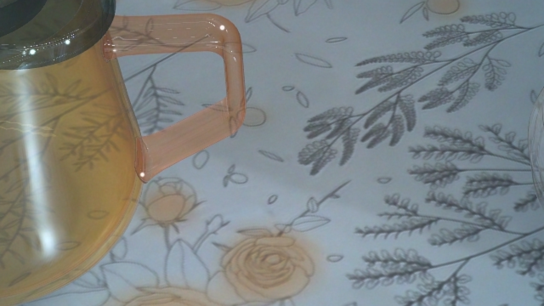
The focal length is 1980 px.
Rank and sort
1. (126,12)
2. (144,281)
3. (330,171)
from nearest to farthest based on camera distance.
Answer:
(144,281) → (330,171) → (126,12)

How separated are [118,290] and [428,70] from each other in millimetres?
141

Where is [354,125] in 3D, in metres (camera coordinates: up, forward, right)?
(0.009, 0.626, 0.026)

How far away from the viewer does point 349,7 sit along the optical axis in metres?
0.669

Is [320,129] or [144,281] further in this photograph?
[320,129]

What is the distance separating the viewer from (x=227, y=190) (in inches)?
23.67

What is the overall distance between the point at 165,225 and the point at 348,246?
55 mm

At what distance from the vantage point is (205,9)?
0.664 meters

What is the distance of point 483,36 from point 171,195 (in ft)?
0.429

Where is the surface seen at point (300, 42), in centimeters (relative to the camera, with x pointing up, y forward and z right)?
(3.7, 65.5, 0.9)

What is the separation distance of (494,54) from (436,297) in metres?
0.113

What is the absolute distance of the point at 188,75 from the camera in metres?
0.639

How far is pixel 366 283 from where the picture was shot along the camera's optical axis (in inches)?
22.71

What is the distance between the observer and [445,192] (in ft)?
1.991

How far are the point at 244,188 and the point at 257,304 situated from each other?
4.8 cm

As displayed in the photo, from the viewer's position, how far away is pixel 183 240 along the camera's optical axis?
1.918 ft

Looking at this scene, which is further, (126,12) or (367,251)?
(126,12)

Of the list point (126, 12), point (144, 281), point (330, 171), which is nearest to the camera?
point (144, 281)

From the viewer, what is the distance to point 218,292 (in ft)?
1.871

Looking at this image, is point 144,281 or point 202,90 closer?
point 144,281

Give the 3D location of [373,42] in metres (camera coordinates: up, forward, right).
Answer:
(0.037, 0.657, 0.034)

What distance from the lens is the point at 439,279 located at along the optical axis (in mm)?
580

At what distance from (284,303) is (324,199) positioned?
0.045 meters
